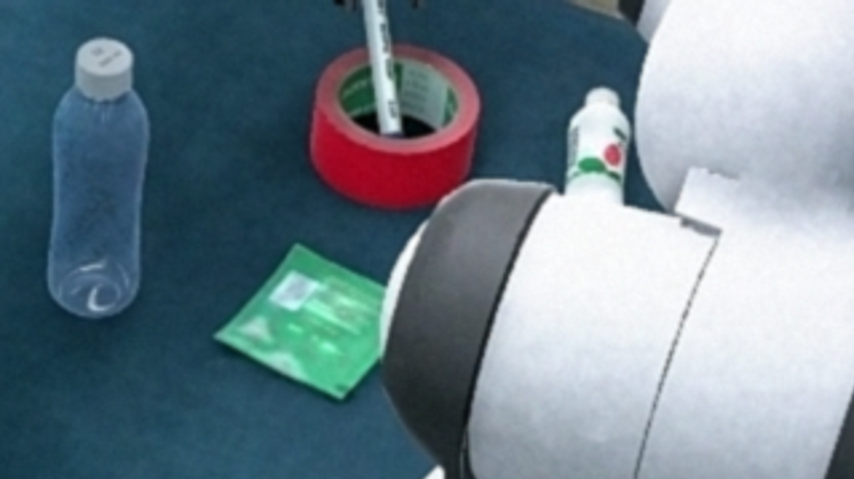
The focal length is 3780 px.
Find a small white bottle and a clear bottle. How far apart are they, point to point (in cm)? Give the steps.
Small white bottle: at (606, 137), depth ≈ 233.6 cm
Clear bottle: at (97, 194), depth ≈ 217.3 cm
Gap across the image ≈ 31.2 cm
Depth gap = 233.6 - 217.3 = 16.3 cm
Distance = √(gap across the image² + depth gap²) = √(31.2² + 16.3²) = 35.2 cm
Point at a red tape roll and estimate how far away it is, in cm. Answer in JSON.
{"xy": [418, 81], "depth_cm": 236.6}
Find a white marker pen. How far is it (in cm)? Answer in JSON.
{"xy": [386, 65], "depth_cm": 234.0}
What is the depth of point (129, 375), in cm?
222.8
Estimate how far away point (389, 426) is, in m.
2.215
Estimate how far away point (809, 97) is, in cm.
132.6
